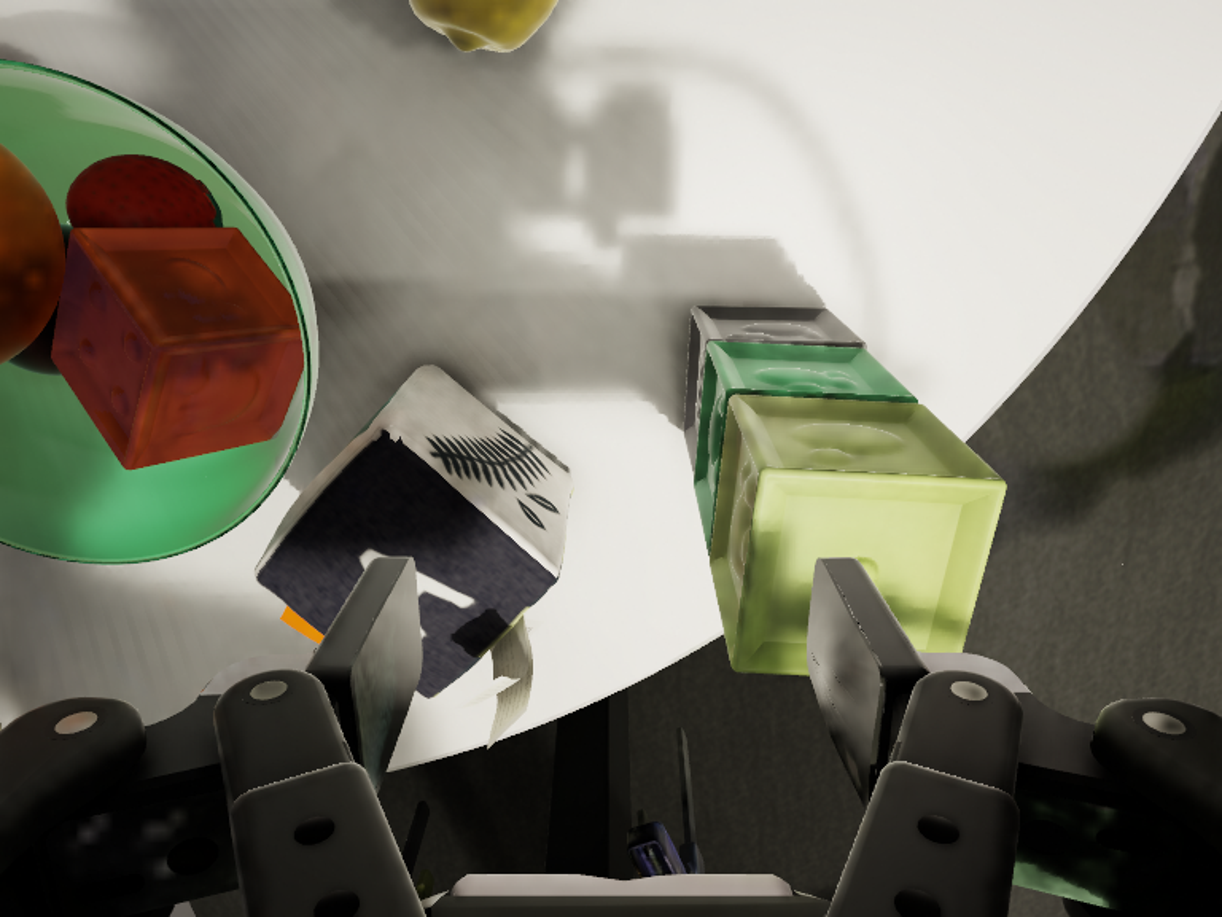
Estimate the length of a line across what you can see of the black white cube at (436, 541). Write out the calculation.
Physical size ≈ 8.3 cm
Edge pixels: (323, 471), (535, 603)
Apparent size = √((535 - 323)² + (603 - 471)²) = 250 px
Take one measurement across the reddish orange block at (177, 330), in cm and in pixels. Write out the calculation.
Physical size ≈ 7.5 cm
Edge pixels: (177, 228), (177, 460)
Apparent size = 460 - 228 = 232 px
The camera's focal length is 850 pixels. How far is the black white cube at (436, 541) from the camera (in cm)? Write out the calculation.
Depth = focal length · physical size / apparent size = 850 · 8.3 / 250 = 28.2 cm
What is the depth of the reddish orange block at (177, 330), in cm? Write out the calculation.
Depth = focal length · physical size / apparent size = 850 · 7.5 / 232 = 27.5 cm
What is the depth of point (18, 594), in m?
0.38
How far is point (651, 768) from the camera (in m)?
1.39
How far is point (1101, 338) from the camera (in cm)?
110.1
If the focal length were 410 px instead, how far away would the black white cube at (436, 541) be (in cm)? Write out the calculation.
Depth = focal length · physical size / apparent size = 410 · 8.3 / 250 = 13.6 cm
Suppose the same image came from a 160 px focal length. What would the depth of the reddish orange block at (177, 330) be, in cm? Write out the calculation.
Depth = focal length · physical size / apparent size = 160 · 7.5 / 232 = 5.2 cm
